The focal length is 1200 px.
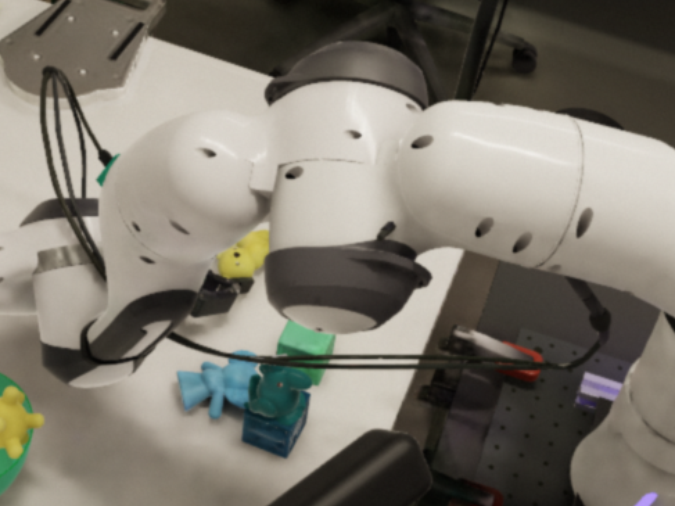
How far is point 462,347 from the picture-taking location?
1.227m

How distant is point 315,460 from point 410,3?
162.3 cm

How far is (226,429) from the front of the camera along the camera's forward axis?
51.07 inches

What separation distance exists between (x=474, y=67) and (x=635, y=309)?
39.7 centimetres

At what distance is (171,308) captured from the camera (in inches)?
39.35

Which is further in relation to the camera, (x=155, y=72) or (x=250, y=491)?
(x=155, y=72)

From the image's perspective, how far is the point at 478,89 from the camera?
9.043ft

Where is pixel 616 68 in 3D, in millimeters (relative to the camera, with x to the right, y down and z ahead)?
(674, -446, 2878)

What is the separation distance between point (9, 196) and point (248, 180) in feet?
2.345

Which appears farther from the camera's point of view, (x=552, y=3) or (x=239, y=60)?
(x=552, y=3)

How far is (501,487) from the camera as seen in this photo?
1138 mm

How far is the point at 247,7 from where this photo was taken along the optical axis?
9.388ft

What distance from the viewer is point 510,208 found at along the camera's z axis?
0.788 meters

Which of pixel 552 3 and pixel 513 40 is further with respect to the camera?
pixel 552 3

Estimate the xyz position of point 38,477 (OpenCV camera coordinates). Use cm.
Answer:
(-30.5, 22.9, 123.1)

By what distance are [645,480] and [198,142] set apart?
0.488 metres

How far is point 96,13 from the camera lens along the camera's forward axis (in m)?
1.740
